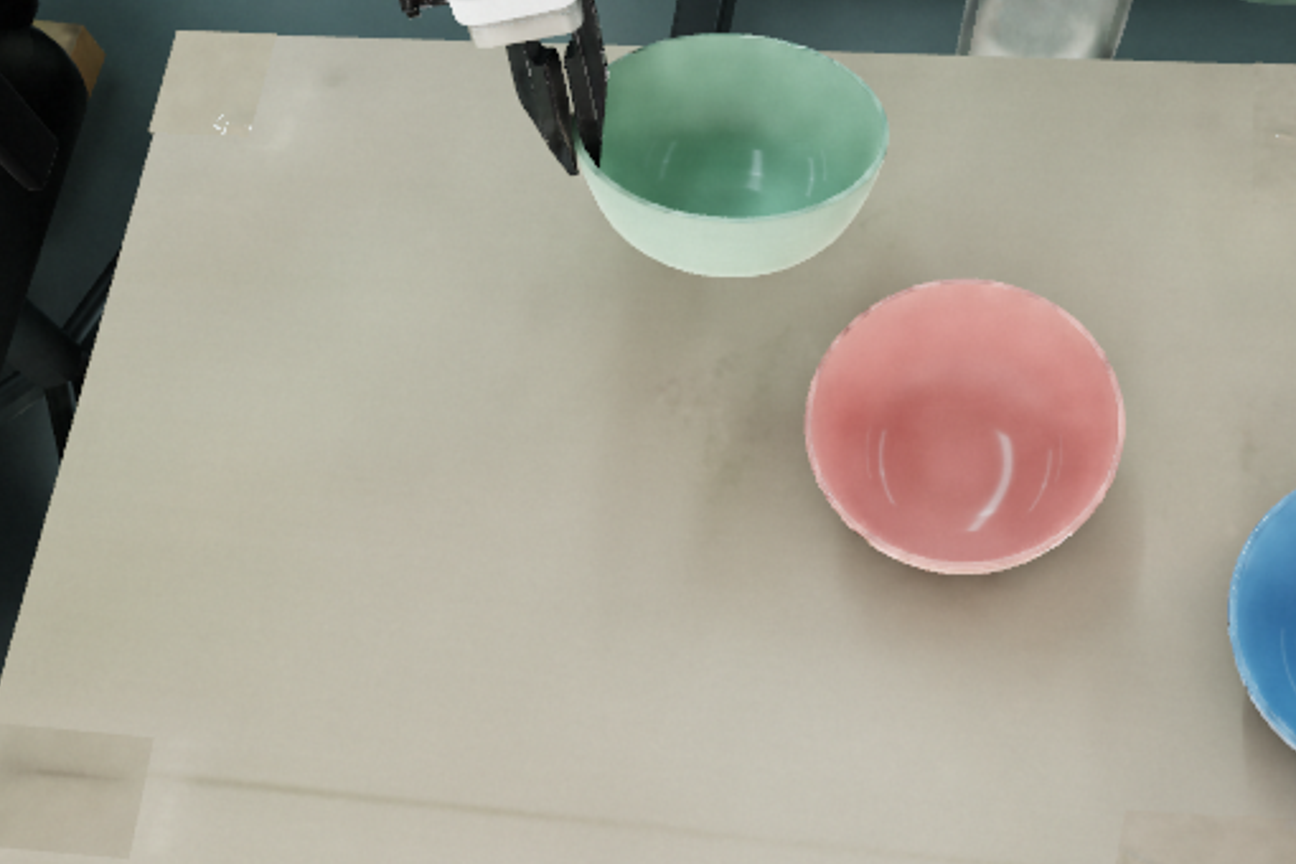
Tell me how wide the pink bowl near x=972, y=412 is. Use inches. Answer in JSON.
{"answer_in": 5.2}
i need the depth for the green bowl near x=705, y=166
Use inches. Answer in JSON.
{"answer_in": 29.9}
Please report the distance between the lens and the pink bowl near x=972, y=412. Use inches. Answer in JSON.
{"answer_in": 29.9}
